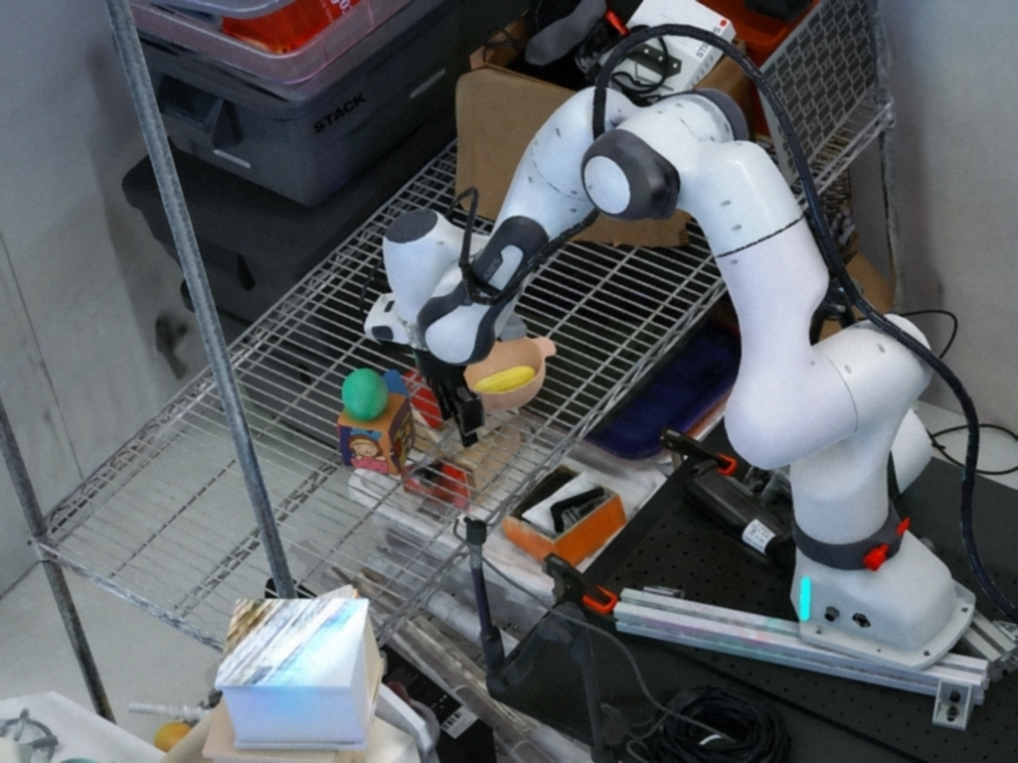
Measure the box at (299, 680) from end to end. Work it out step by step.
Actual size ≈ 16.9 cm
Endpoints: (299, 599), (299, 748)
Size in the image = 748 − 599 = 149 px
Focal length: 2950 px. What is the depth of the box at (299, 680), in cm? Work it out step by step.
Distance from the camera = focal length × actual size ÷ size in the image = 2950 × 16.9 ÷ 149 = 334.6 cm
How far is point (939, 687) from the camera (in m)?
3.435
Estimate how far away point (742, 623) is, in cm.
355.5
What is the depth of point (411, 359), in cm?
483.3
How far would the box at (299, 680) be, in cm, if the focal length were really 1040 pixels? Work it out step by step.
Distance from the camera = focal length × actual size ÷ size in the image = 1040 × 16.9 ÷ 149 = 118.0 cm
